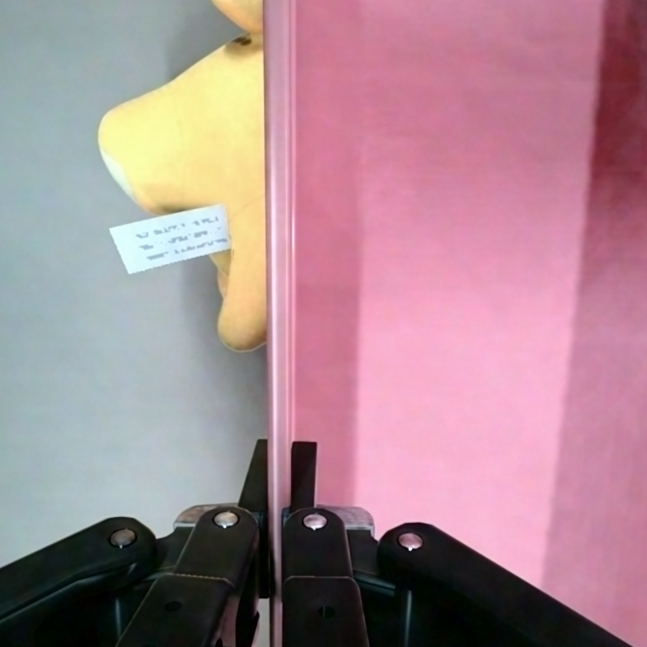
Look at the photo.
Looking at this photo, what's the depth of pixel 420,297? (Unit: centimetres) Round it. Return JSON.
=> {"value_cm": 22}
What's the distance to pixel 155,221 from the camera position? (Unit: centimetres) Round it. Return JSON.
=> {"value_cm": 25}
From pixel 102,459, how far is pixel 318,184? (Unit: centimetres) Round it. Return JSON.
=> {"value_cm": 29}
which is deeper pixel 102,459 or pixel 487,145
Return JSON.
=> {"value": "pixel 102,459"}
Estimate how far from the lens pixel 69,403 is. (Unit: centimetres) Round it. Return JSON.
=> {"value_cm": 40}
